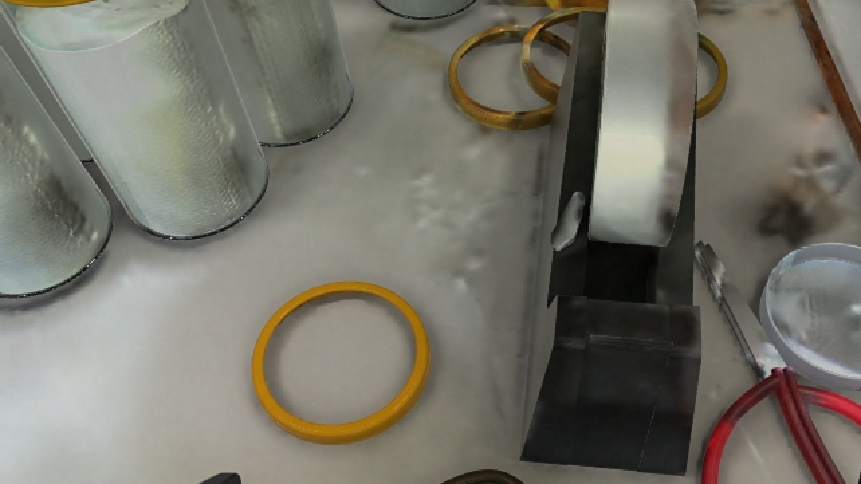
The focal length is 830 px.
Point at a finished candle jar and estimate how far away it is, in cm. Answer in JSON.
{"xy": [177, 174], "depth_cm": 35.9}
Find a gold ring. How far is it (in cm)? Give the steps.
Position in the image: (286, 418)
Edges: (260, 403), (422, 322)
Span in the image = sqrt((422 - 260)^2 + (403 - 322)^2) = 181 px
True span ≈ 7.4 cm
Distance = focal length * true span / span in the image = 830 * 7.4 / 181 = 33.9 cm
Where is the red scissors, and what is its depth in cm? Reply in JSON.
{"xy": [754, 335], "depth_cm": 35.9}
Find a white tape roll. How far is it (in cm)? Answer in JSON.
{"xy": [626, 156], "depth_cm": 27.5}
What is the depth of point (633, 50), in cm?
27.3
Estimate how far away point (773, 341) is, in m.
0.358
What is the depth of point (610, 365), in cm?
27.3
